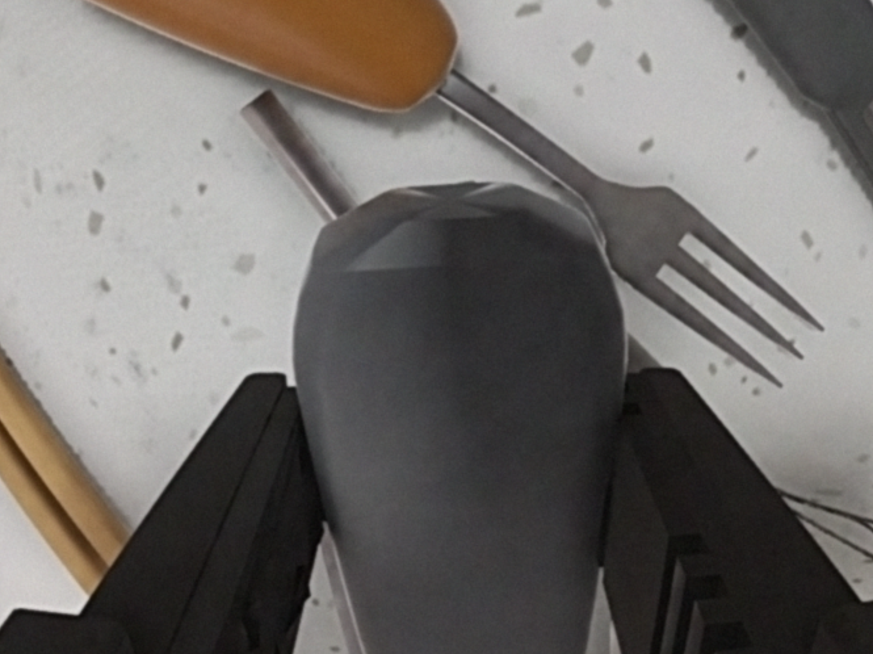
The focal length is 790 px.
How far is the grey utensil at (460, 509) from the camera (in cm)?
6.5
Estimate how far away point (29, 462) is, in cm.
12.9
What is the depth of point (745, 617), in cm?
3.7
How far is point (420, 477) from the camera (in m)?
0.061
